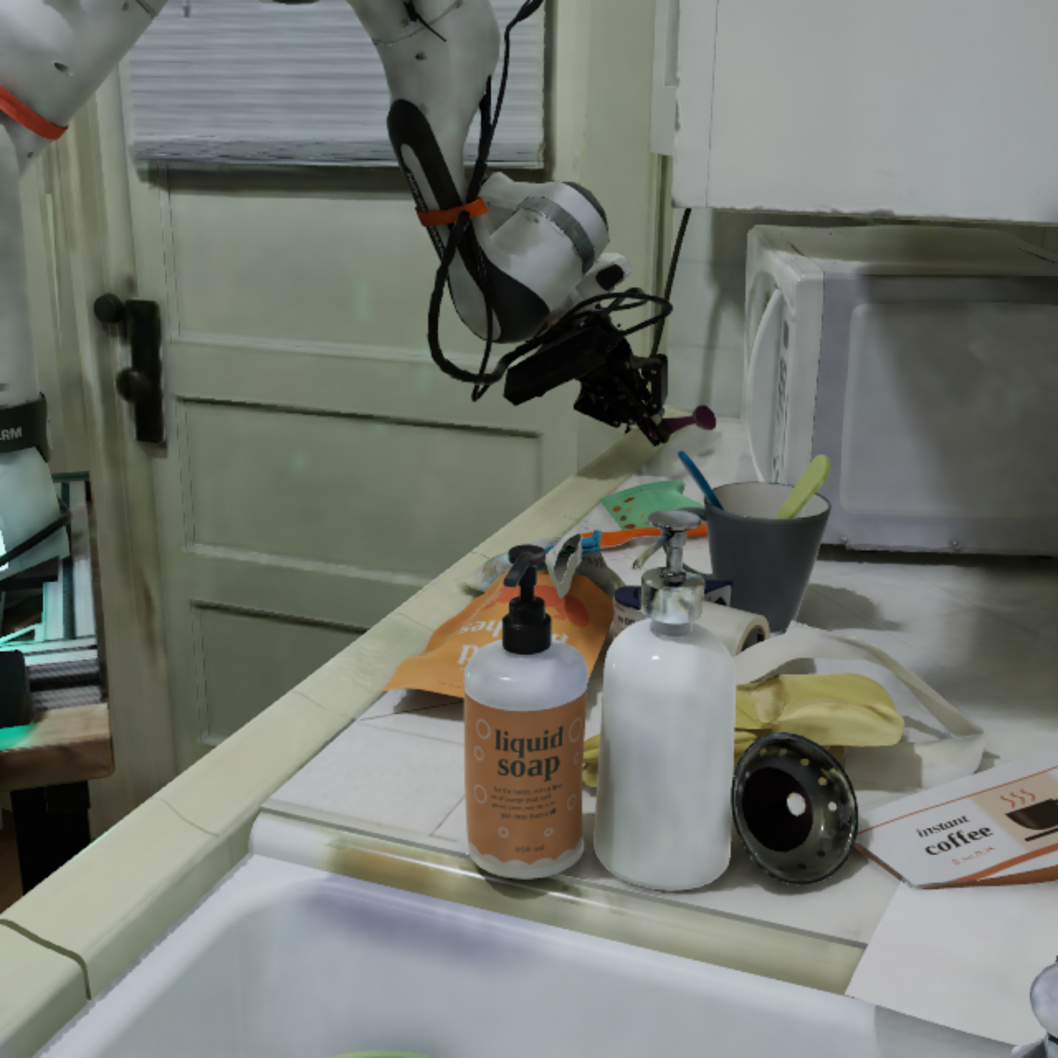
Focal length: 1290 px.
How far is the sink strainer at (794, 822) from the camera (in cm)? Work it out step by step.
Real size ~ 8.3 cm
Endpoints: (794, 733), (794, 884)
Size in pixels = 884 - 733 = 151 px
Depth = focal length * real size / size in pixels = 1290 * 8.3 / 151 = 70.9 cm
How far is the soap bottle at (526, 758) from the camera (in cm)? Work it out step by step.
Real size ~ 6.3 cm
Endpoints: (464, 759), (583, 758)
Size in pixels = sqrt((583 - 464)**2 + (759 - 758)**2) = 119 px
Depth = focal length * real size / size in pixels = 1290 * 6.3 / 119 = 68.3 cm
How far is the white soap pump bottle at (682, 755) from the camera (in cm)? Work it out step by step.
Real size ~ 7.2 cm
Endpoints: (598, 751), (733, 758)
Size in pixels = sqrt((733 - 598)**2 + (758 - 751)**2) = 135 px
Depth = focal length * real size / size in pixels = 1290 * 7.2 / 135 = 68.8 cm
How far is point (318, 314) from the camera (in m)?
2.04
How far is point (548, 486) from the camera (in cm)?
197.6
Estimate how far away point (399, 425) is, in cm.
204.8
